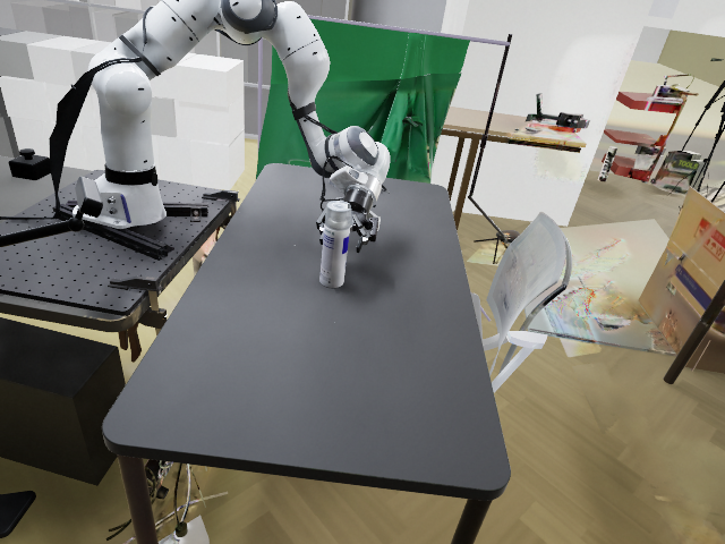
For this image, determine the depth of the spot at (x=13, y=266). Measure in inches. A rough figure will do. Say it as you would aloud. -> forty-four inches
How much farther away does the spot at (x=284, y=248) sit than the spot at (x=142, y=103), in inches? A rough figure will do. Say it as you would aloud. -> eleven inches
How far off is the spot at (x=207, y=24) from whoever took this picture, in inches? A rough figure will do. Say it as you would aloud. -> forty-four inches
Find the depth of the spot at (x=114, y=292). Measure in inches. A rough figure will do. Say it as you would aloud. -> forty-two inches
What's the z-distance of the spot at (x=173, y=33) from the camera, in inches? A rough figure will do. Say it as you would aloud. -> forty-three inches
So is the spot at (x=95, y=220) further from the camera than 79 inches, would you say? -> no
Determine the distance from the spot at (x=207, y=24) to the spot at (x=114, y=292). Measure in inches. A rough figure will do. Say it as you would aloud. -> twenty-five inches
